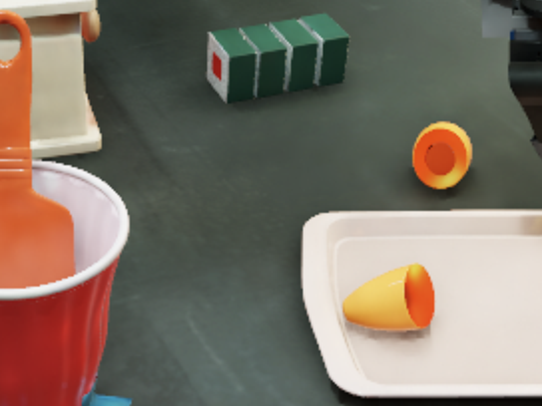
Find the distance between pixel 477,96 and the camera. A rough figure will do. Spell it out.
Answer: Eighty-three centimetres
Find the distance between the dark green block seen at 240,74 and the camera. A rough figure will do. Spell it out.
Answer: Seventy-nine centimetres
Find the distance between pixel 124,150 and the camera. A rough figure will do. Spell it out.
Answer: Seventy-five centimetres
